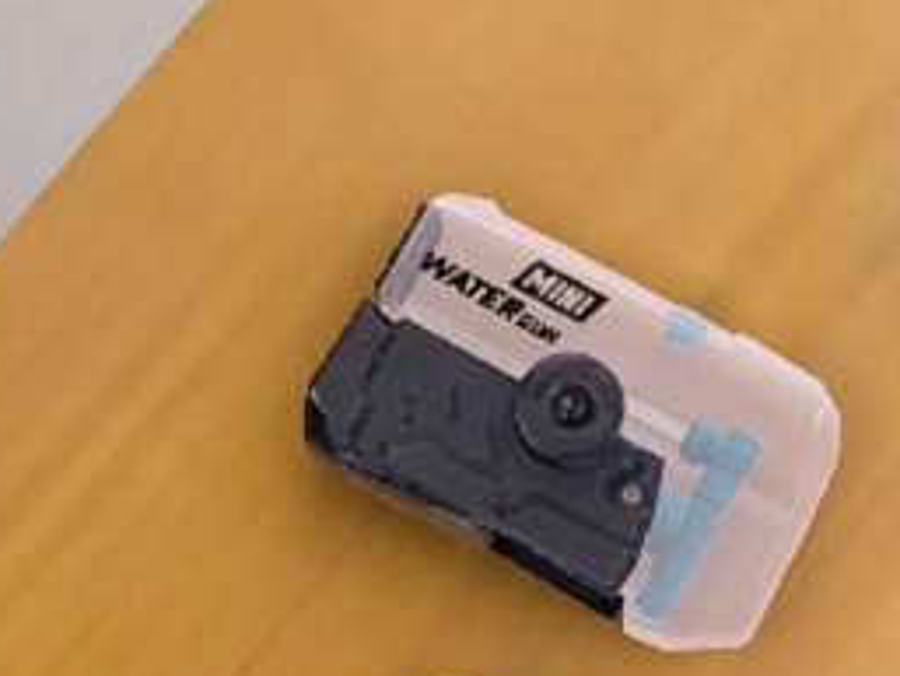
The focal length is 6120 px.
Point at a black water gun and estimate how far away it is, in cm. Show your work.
Position in the image: (442, 404)
Endpoints: (357, 306), (798, 545)
Apparent size = √((798 - 357)² + (545 - 306)²) = 502 px
Physical size ≈ 9.5 cm
Distance = focal length × physical size / apparent size = 6120 × 9.5 / 502 = 115.8 cm
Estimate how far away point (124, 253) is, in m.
1.192
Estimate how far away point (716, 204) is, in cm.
119.2
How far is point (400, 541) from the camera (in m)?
1.179
